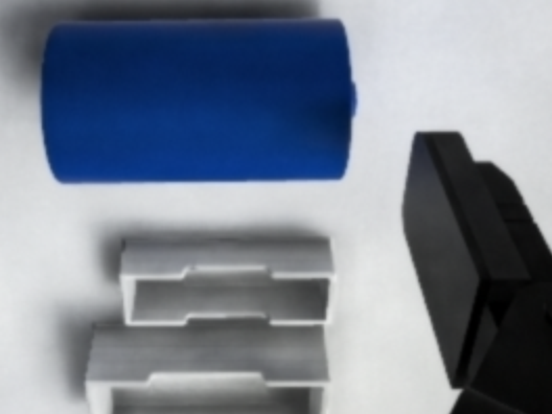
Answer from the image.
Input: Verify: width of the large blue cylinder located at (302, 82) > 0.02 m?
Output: Yes.
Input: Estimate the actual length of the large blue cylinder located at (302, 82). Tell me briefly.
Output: 0.058 m or so.
